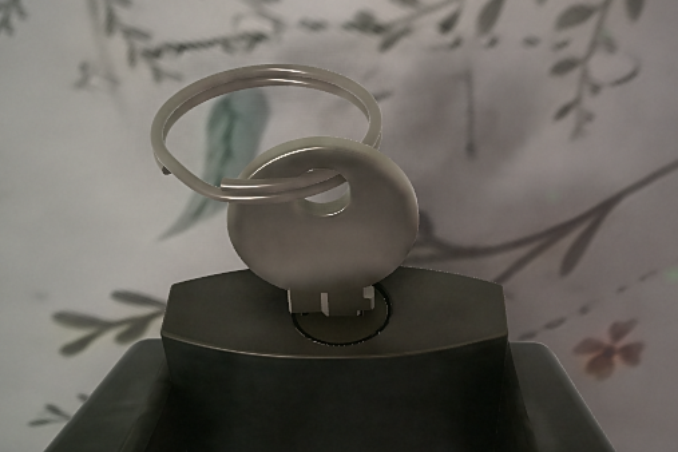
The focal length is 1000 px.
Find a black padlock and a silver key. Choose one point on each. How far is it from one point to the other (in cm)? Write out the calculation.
Black padlock: pixel (326, 445), depth ≈ 9.9 cm
Silver key: pixel (343, 260), depth ≈ 8.9 cm
Offset in the image plane ≈ 1.8 cm
Depth offset = 9.9 - 8.9 = 1.0 cm
Straight-line distance = √(offset in the image plane² + depth offset²) = √(1.8² + 1.0²) = 2.1 cm
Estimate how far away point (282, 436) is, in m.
0.098
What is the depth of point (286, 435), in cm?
9.8
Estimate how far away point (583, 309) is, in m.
0.140
